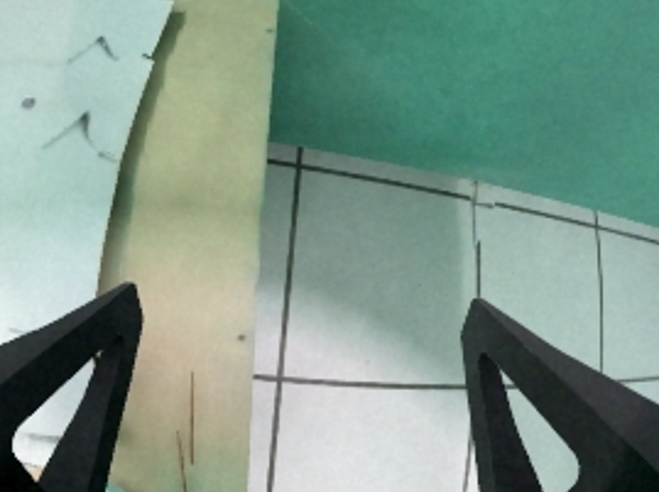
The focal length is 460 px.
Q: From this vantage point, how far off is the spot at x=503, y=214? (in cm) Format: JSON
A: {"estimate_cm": 71.3}
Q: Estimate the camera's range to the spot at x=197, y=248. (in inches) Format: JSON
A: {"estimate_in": 11.2}
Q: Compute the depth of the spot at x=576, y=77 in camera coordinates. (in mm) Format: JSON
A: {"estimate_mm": 415}
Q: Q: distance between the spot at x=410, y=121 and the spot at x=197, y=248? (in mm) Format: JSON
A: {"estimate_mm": 357}
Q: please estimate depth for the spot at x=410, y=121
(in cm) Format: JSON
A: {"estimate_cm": 54.6}
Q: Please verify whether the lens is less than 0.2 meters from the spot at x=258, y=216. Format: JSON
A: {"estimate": false}
